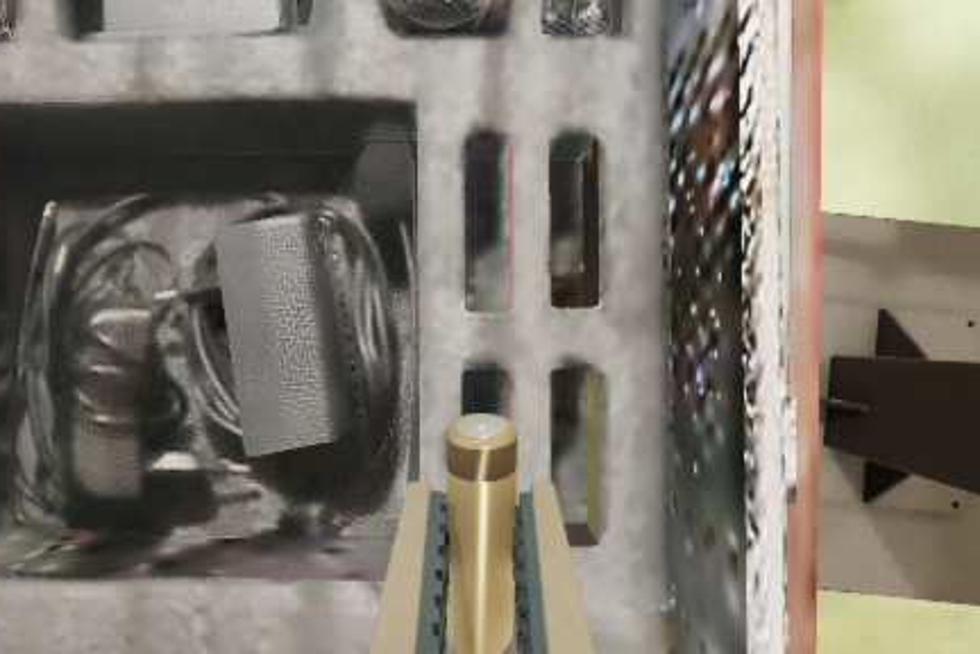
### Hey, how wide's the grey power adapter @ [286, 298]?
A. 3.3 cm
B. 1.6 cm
A

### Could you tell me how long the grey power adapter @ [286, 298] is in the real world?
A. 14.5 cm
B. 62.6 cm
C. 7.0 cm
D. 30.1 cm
C

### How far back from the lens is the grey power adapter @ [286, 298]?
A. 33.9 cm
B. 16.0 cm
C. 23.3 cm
B

